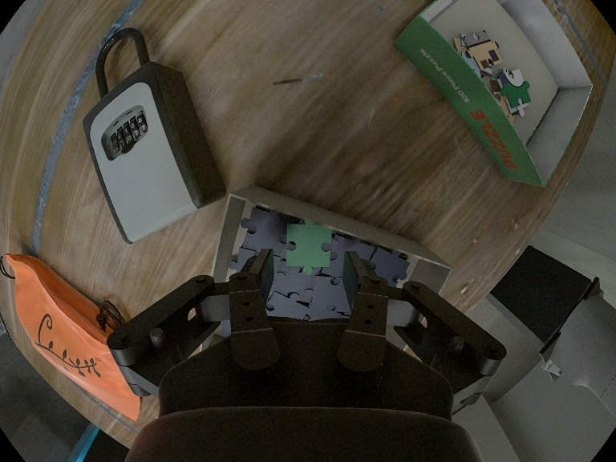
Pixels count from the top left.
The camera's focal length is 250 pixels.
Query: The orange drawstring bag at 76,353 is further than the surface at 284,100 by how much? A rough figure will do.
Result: 4 centimetres
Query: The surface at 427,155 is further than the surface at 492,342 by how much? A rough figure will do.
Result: 12 centimetres
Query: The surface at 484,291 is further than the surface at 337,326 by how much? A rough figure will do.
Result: 13 centimetres
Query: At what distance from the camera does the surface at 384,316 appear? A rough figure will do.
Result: 8 centimetres
